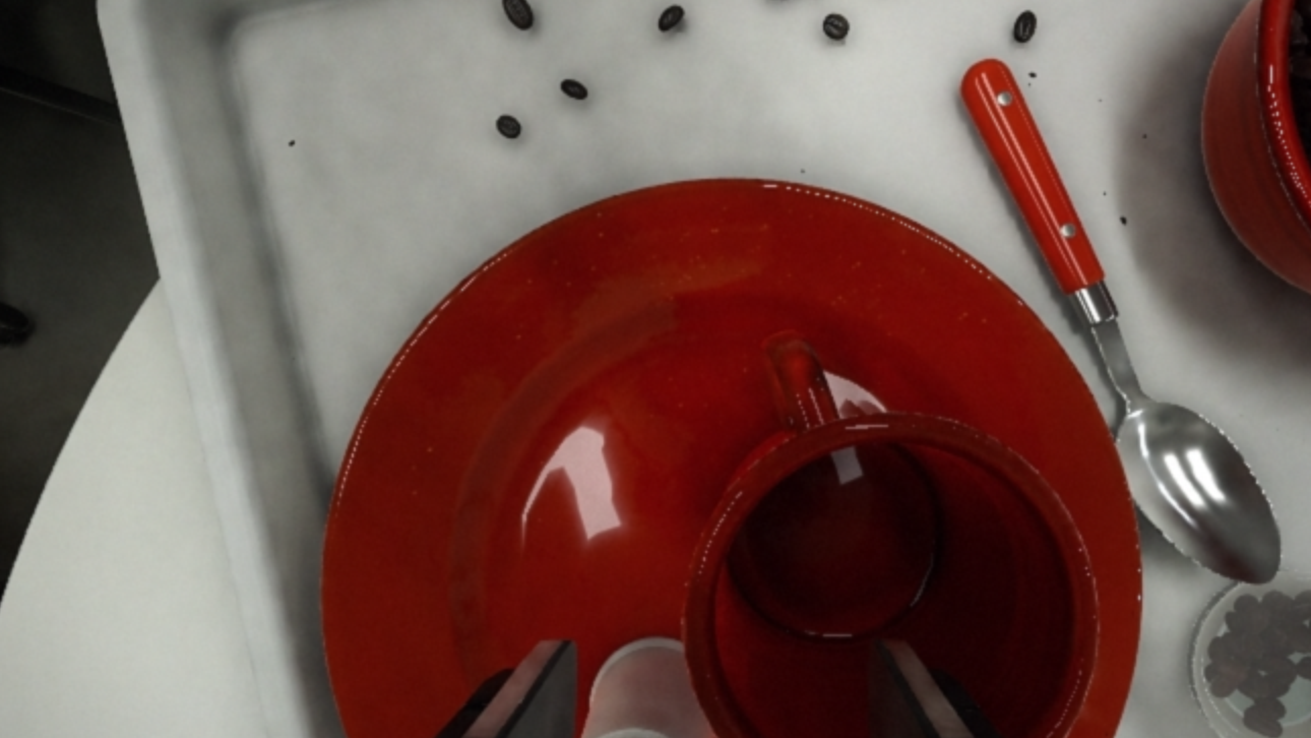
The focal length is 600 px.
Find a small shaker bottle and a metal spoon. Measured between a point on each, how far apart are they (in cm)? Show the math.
Small shaker bottle: at (631, 698), depth ≈ 17.5 cm
Metal spoon: at (1220, 497), depth ≈ 20.6 cm
Offset in the image plane ≈ 20.2 cm
Depth offset = 20.6 - 17.5 = 3.1 cm
Straight-line distance = √(offset in the image plane² + depth offset²) = √(20.2² + 3.1²) = 20.4 cm
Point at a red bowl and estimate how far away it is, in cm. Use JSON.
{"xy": [1267, 173], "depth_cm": 18.0}
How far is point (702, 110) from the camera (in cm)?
21.4
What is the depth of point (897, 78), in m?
0.216
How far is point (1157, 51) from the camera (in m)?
0.218
